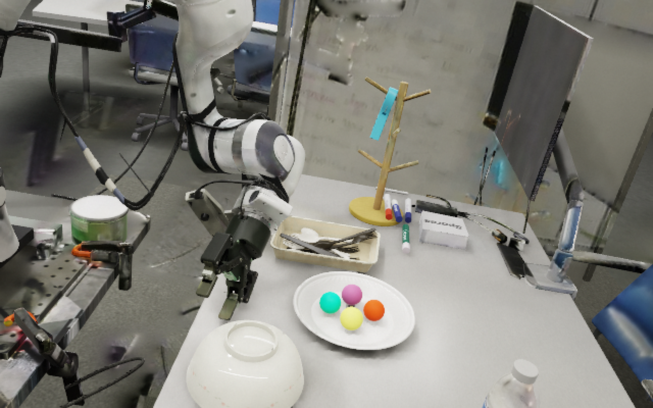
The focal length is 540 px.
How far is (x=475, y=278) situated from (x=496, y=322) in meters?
0.152

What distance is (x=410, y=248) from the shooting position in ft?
4.161

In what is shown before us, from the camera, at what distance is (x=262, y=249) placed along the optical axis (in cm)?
92.6

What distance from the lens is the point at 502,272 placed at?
1234 mm

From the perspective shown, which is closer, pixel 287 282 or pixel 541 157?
pixel 287 282

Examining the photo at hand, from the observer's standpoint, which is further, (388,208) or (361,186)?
(361,186)

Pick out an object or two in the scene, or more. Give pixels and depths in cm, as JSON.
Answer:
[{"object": "wooden mug tree", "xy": [374, 214], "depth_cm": 136.6}, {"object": "small white box", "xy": [443, 226], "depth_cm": 131.2}, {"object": "yellow ball", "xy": [353, 314], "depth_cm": 93.9}, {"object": "white bowl", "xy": [244, 365], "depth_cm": 75.3}]

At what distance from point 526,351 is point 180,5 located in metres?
0.827

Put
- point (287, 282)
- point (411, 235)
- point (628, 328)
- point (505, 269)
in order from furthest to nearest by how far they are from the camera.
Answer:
point (628, 328) → point (411, 235) → point (505, 269) → point (287, 282)

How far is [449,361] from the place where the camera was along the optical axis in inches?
36.62

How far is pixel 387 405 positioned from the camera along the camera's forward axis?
817 mm

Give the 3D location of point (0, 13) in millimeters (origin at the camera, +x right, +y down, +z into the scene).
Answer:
(-442, -258, 734)

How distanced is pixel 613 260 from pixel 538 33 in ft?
2.404

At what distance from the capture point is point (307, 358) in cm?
88.1

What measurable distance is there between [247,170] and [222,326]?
264mm

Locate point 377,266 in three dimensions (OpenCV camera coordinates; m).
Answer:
(0.109, 0.136, 1.171)

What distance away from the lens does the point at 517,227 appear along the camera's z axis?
1.467m

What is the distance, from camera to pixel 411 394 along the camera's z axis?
846 millimetres
